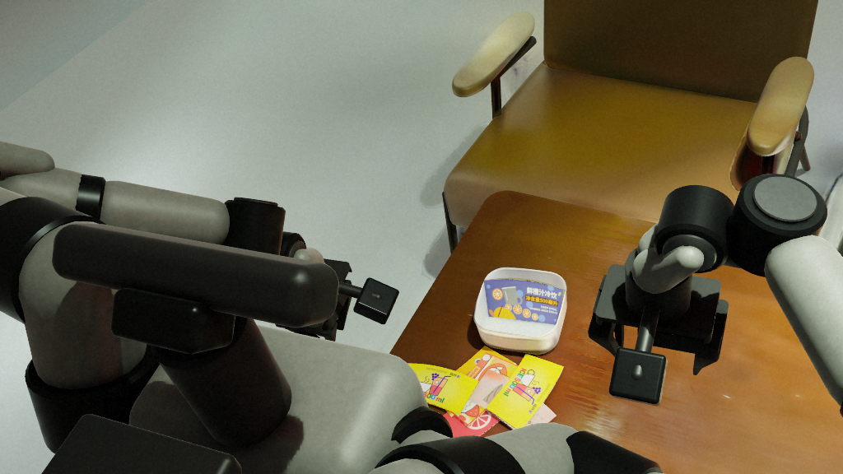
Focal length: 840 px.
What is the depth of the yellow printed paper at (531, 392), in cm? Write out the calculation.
True size ≈ 6.0 cm
Endpoints: (510, 377), (544, 402)
Size in the image = sqrt((544 - 510)^2 + (402 - 377)^2) = 42 px
Distance = focal length * true size / size in the image = 840 * 6.0 / 42 = 120.0 cm
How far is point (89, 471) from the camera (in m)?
0.465
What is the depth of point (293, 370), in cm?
57.3
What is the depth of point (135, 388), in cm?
60.8
